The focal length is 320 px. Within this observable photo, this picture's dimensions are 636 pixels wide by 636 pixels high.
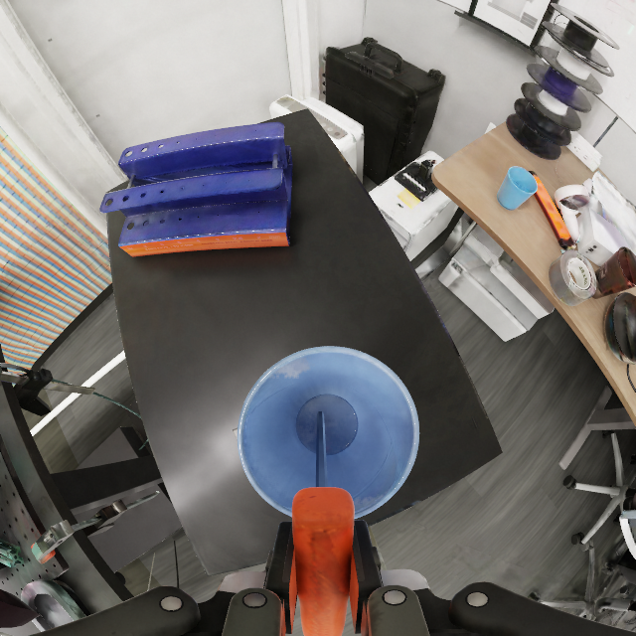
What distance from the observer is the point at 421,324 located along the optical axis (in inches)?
11.90

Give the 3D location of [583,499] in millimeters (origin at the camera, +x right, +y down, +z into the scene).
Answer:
(1310, 893, 1016)

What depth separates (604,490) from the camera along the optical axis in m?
0.89

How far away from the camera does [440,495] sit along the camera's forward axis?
3.585 ft

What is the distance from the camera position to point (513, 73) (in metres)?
0.73

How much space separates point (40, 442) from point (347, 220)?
188.4cm

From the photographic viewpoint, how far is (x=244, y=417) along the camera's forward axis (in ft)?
0.50

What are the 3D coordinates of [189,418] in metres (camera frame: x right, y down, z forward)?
(-0.123, 0.097, 0.281)

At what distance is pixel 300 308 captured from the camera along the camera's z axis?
12.20 inches

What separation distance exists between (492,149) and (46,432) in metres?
2.21

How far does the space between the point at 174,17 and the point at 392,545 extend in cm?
210.8

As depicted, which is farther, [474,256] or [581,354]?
[581,354]

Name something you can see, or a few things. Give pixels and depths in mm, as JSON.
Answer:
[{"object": "grey tape roll", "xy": [588, 280], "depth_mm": 525}, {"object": "blue metal bracket", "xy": [204, 212], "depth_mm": 307}, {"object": "filament spool", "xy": [572, 92], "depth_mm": 489}]

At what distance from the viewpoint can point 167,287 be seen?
32.1cm

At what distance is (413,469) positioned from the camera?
0.26 metres

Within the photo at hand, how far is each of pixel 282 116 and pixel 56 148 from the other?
2.833ft

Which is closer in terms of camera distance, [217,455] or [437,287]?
[217,455]

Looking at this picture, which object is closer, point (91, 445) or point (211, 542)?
point (211, 542)
